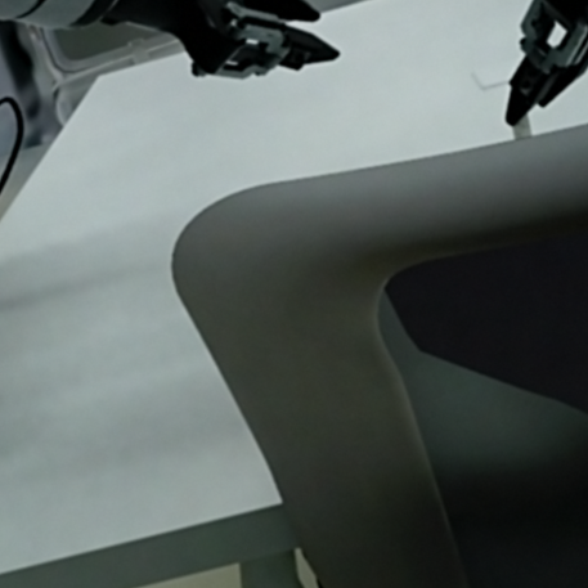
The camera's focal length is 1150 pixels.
Q: How far away from the viewer does the spot at pixel x=156, y=310 sit?
A: I'd say 29.2 inches.
Q: What is the depth value of the spot at pixel x=54, y=207?
A: 41.0 inches or so.
Q: Has the spot at pixel x=49, y=282 got more than 27 inches of space between it and the camera?
A: yes
Q: For my depth test, please say which of the spot at pixel x=167, y=346 and the spot at pixel x=124, y=454 is the farther object.
A: The spot at pixel x=167, y=346 is farther.
Q: how far between the spot at pixel x=577, y=273 and the spot at pixel x=124, y=454
A: About 11.0 inches, straight-line.
Q: How far from the camera would you say the spot at pixel x=508, y=335 is?
A: 16.0 inches from the camera.
Q: what depth is the spot at pixel x=577, y=273 at
A: Looks like 15.0 inches.
Q: Checking: how far is the spot at pixel x=508, y=335 from the spot at pixel x=49, y=282?
A: 20.4 inches or so.
